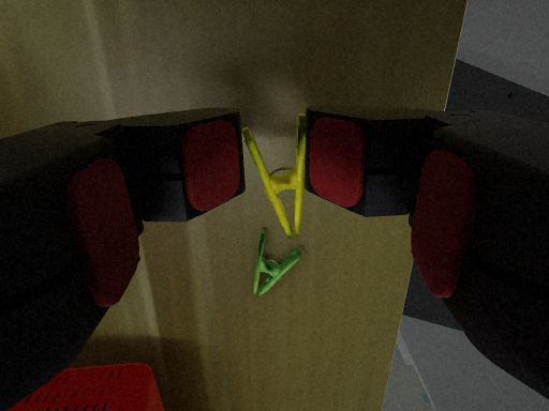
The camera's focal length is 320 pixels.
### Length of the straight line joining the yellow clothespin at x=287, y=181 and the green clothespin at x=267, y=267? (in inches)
4.7

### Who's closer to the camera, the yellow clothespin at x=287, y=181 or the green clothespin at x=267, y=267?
yellow clothespin

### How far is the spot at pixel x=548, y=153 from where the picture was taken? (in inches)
2.5

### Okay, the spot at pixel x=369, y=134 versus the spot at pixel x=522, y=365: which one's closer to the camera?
spot at pixel x=522, y=365

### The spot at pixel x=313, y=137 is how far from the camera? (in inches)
5.3

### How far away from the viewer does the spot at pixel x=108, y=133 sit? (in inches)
3.9

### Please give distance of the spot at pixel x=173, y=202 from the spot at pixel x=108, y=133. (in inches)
1.3

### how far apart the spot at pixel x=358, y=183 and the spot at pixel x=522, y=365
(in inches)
2.9

